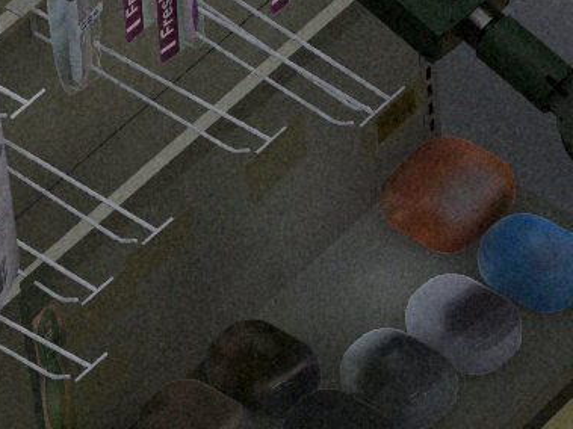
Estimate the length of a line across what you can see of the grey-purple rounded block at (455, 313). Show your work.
Real size: about 11.4 cm
Opposite edges: (420, 287), (510, 356)
Size in pixels = sqrt((510 - 420)^2 + (356 - 287)^2) = 113 px
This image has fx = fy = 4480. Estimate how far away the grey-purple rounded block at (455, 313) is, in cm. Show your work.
Distance from the camera = focal length * real size / size in pixels = 4480 * 11.4 / 113 = 452.0 cm
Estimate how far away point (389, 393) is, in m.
4.35
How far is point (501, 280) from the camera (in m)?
4.46
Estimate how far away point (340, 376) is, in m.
4.40
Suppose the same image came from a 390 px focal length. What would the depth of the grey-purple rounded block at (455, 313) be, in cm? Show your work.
Distance from the camera = focal length * real size / size in pixels = 390 * 11.4 / 113 = 39.3 cm
